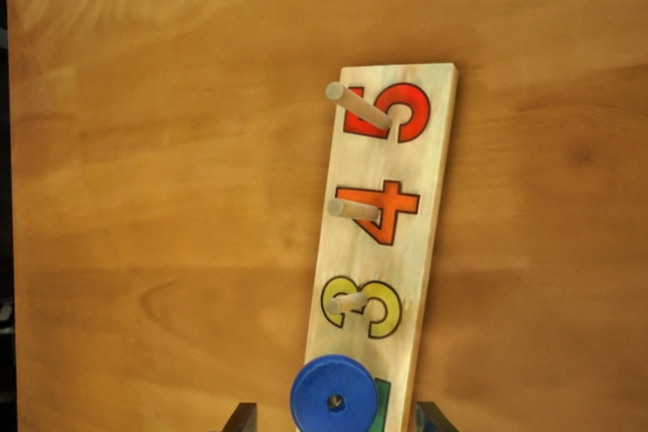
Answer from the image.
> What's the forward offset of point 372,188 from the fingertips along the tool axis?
2.0cm
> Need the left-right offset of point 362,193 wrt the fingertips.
1.3cm to the right
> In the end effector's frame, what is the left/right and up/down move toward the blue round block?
0.1cm to the left and 1.7cm up
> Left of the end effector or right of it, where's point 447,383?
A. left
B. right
B.
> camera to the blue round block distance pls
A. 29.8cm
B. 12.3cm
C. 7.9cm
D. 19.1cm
D.
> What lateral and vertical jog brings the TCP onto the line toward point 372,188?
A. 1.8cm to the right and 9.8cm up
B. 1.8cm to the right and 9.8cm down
A.
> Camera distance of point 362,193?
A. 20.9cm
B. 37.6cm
A.
